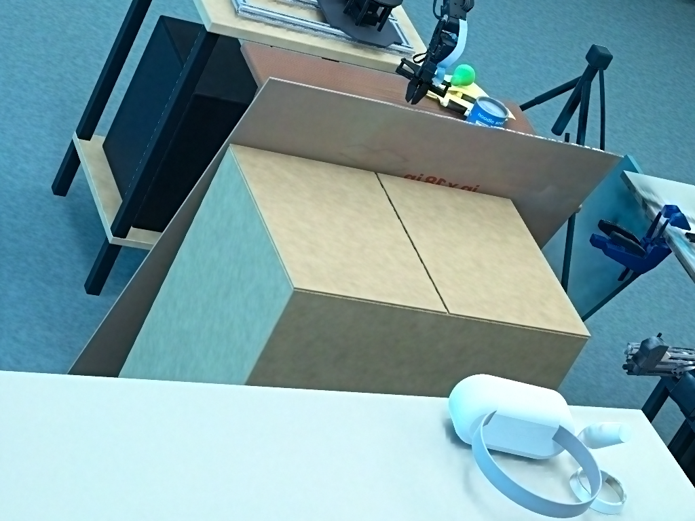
I want to know how far the green pear at (463, 76) is from the camera.
4.08 m
Which object lies further away from the lens, point (329, 228) or point (357, 486)?
Point (329, 228)
Roughly how much farther back than point (387, 519) is point (35, 179)?
1.68 m
Which is farther out, point (389, 27) or point (216, 441)?
Point (389, 27)
